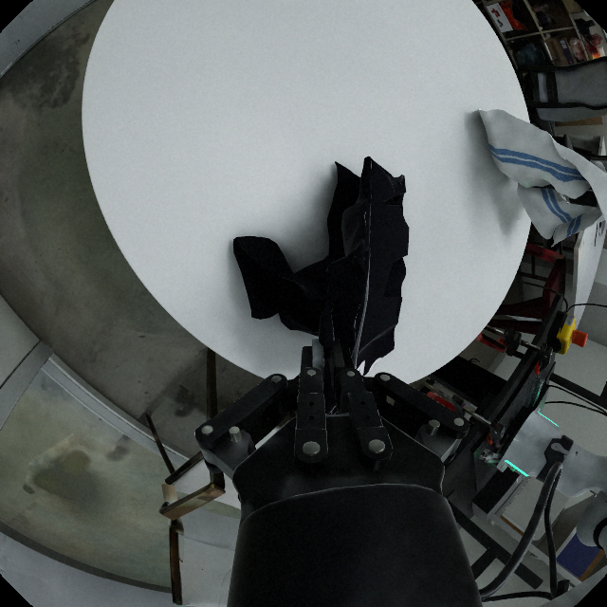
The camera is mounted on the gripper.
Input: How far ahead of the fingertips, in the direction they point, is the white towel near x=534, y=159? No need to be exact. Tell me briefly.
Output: 19 centimeters in the pointing direction.
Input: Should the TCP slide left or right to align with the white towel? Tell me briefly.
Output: Easy: right.
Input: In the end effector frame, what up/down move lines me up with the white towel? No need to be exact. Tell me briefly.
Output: Estimate: 20 centimeters up.
